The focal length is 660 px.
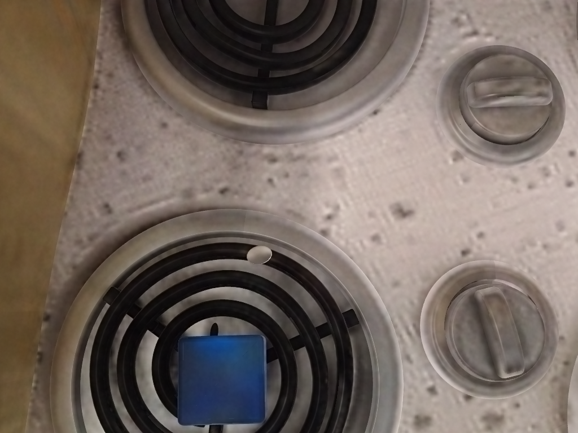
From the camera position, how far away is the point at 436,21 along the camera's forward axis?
290mm

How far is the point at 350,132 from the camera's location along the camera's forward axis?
0.280 metres

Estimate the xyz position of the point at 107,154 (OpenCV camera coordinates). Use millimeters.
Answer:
(-77, -26, 278)

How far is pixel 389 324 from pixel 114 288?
0.107 metres

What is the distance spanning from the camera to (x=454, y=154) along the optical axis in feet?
0.914

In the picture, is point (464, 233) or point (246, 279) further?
point (464, 233)

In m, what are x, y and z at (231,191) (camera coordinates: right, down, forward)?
(-0.024, -0.010, 0.275)

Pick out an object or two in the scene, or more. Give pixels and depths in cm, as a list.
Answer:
- stove knob (500,103): 26.7 cm

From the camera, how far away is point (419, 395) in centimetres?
26.0

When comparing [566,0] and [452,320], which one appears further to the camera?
[566,0]

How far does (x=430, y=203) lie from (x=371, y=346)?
6.6 centimetres

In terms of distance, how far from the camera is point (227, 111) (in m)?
0.270

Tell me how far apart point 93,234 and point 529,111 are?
0.186 meters

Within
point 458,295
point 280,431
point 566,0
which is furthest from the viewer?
point 566,0

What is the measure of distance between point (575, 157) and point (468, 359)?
0.100 metres

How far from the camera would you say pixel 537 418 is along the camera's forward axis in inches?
10.16

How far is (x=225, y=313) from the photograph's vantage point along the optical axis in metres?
0.248

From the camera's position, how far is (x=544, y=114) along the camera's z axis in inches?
10.60
